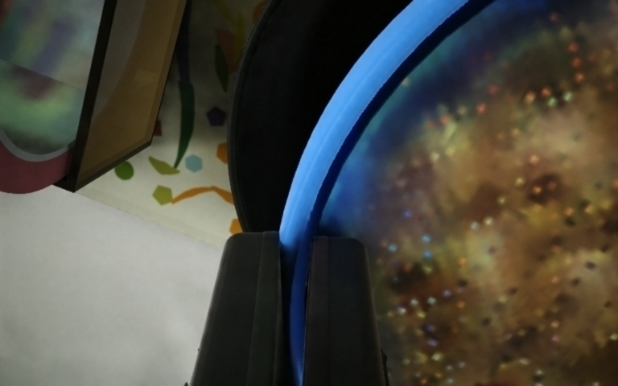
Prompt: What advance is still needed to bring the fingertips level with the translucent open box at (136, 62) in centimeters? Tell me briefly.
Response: Roughly 12.6 cm.

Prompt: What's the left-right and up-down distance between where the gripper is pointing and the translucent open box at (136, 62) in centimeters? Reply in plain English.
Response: Needs 5.2 cm left and 1.1 cm up to point at the translucent open box at (136, 62).

